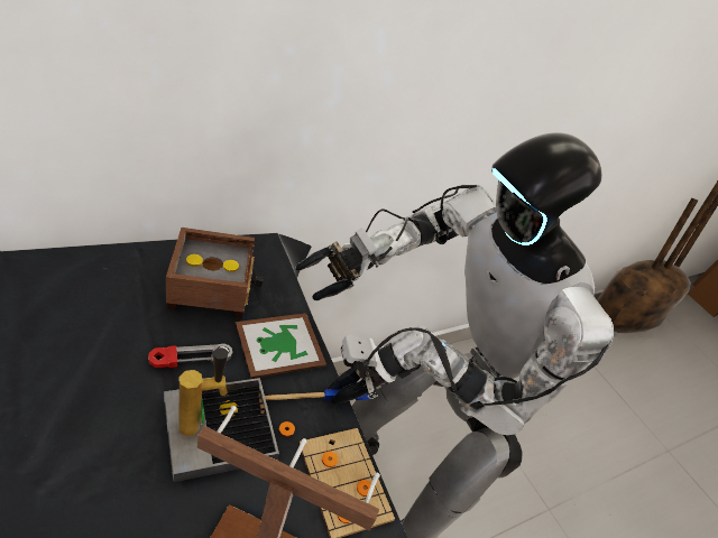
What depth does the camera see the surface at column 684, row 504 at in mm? 1885
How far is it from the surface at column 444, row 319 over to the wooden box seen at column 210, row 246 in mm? 1166
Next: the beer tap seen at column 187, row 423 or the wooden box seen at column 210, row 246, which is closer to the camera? beer tap
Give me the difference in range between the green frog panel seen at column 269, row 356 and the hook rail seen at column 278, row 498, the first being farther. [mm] 377
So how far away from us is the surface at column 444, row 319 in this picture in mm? 2070
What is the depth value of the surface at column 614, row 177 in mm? 1903
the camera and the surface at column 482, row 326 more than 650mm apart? yes
